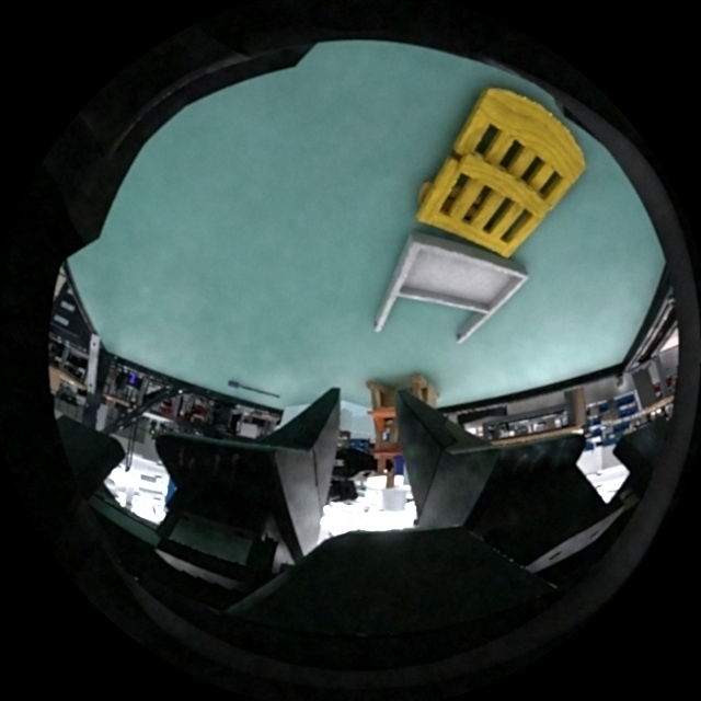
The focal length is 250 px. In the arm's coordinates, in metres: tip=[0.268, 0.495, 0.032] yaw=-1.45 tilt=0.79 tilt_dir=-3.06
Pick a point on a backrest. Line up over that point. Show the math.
Backrest: pixel (478, 169)
Going straight down, the gripper lands at: (374, 246)
Offset right in the image ≈ 0.047 m
Offset up in the image ≈ 0.070 m
Image right, in the arm's axes = (cos(yaw), sin(yaw)) = (cos(-1.45), sin(-1.45)) = (0.121, -0.993)
Image up, in the arm's axes = (-sin(yaw), cos(yaw)) = (0.993, 0.121)
Move = offset right · image right + offset up · image up = 0.047 · (0.121, -0.993) + 0.070 · (0.993, 0.121) = (0.075, -0.038) m
Target = tip + move = (0.268, 0.495) + (0.075, -0.038) = (0.343, 0.457) m
Distance to move = √(0.075² + (-0.038)²) = 0.084 m
Lined up before the move (within 0.02 m)? 0.084 ≥ 0.02, so no
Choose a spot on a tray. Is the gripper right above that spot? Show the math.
Tray: pixel (474, 289)
Going straight down, the gripper lands at: (374, 246)
Offset right in the image ≈ 0.082 m
Offset up in the image ≈ -0.030 m
Image right, in the arm's axes = (cos(yaw), sin(yaw)) = (cos(-1.45), sin(-1.45)) = (0.121, -0.993)
Image up, in the arm's axes = (-sin(yaw), cos(yaw)) = (0.993, 0.121)
Move = offset right · image right + offset up · image up = 0.082 · (0.121, -0.993) + (-0.030) · (0.993, 0.121) = (-0.020, -0.085) m
Target = tip + move = (0.268, 0.495) + (-0.020, -0.085) = (0.248, 0.410) m
Distance to move = √((-0.020)² + (-0.085)²) = 0.087 m
Lined up (within 0.02 m)? 0.087 ≥ 0.02, so no
